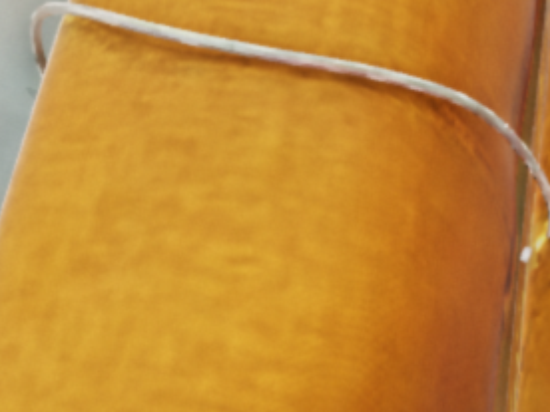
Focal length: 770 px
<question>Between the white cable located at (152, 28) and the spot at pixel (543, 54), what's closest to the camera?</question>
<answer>The white cable located at (152, 28)</answer>
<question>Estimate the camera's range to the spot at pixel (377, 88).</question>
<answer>31.3 cm</answer>
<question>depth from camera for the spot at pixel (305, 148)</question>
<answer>29.9 cm</answer>
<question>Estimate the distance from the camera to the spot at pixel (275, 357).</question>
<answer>27.2 cm</answer>
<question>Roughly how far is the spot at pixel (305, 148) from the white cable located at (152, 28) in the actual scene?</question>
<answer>7.8 cm</answer>
